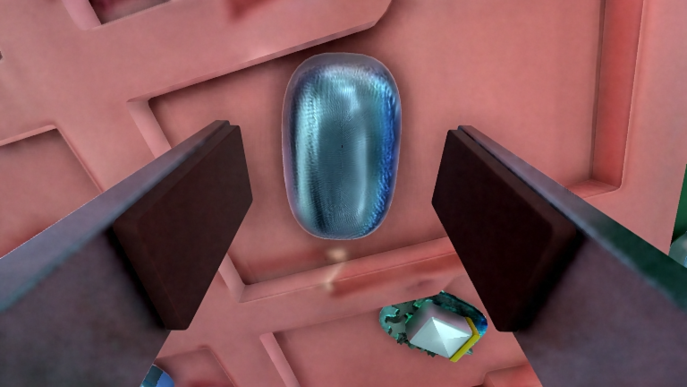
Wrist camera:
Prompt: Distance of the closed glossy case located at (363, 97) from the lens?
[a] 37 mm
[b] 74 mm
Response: b

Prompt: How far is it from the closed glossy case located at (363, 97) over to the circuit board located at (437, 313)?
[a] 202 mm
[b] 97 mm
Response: b

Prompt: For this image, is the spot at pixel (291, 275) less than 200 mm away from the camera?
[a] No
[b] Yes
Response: b

